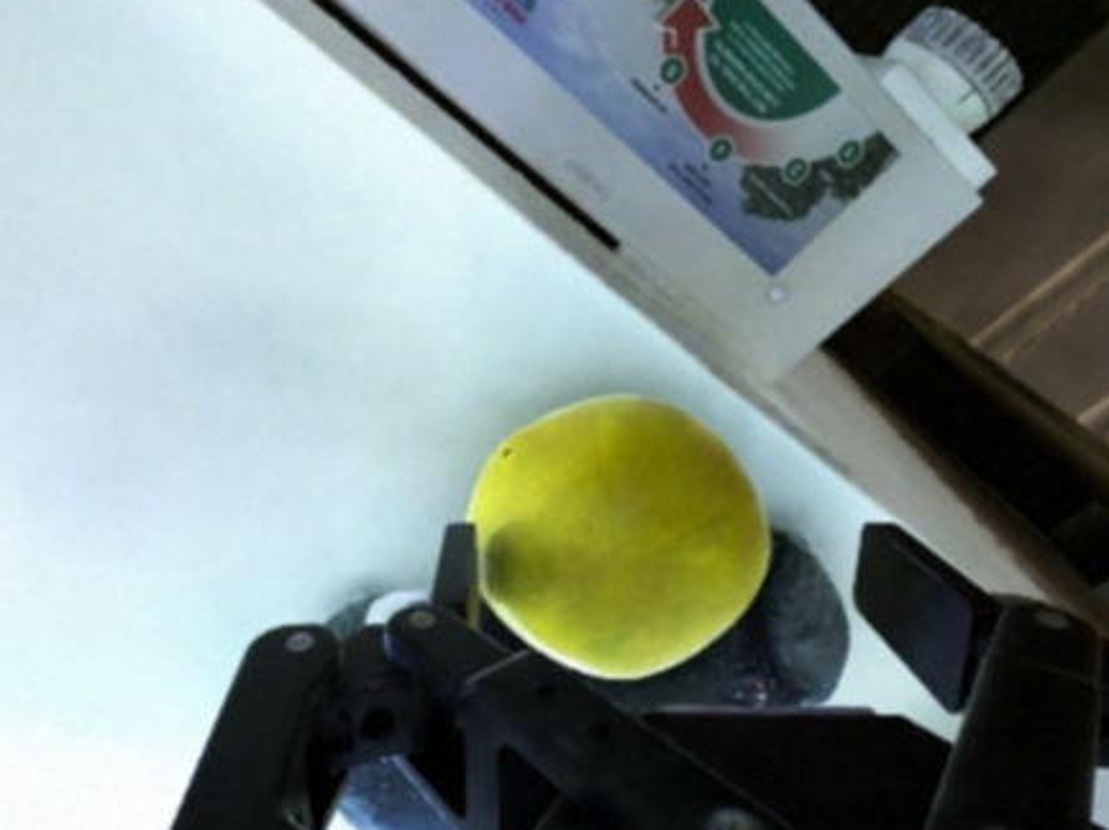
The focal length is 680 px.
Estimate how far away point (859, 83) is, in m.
0.298
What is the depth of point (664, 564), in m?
0.143
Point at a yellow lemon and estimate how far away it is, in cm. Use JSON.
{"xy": [631, 495], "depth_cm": 14.3}
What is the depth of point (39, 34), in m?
0.148
